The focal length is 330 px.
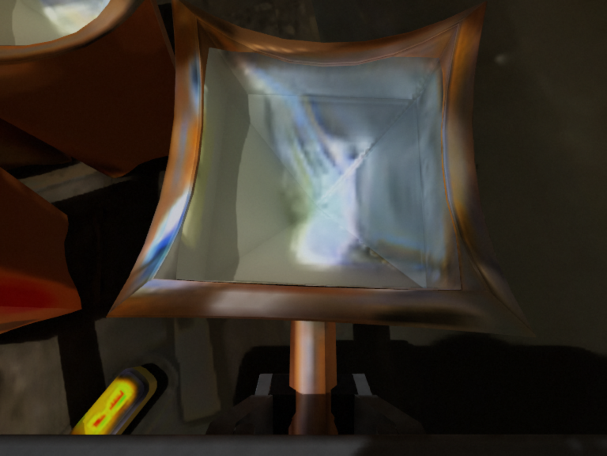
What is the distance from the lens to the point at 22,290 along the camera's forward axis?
0.17 metres

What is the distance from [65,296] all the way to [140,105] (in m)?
0.12

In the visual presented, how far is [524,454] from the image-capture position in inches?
2.99

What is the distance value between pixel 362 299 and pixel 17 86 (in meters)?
0.17

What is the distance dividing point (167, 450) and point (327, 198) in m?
0.09

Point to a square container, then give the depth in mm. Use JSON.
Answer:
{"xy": [376, 155], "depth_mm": 125}

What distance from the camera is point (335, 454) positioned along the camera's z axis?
0.08 metres

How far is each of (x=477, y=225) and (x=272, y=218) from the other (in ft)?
0.22

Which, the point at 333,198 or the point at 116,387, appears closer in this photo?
the point at 333,198

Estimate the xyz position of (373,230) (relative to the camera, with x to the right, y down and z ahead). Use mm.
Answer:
(25, 1, 117)

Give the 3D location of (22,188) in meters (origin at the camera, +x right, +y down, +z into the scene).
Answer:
(-0.165, -0.023, 0.194)

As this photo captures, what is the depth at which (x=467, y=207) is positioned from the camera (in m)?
0.09

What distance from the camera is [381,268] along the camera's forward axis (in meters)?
0.11

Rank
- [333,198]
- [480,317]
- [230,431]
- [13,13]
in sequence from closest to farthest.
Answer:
[480,317] → [230,431] → [333,198] → [13,13]

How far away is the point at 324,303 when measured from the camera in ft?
0.29

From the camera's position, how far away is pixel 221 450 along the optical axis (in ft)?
0.25

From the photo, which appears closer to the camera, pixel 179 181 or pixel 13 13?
pixel 179 181

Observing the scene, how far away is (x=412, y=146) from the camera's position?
4.63 inches
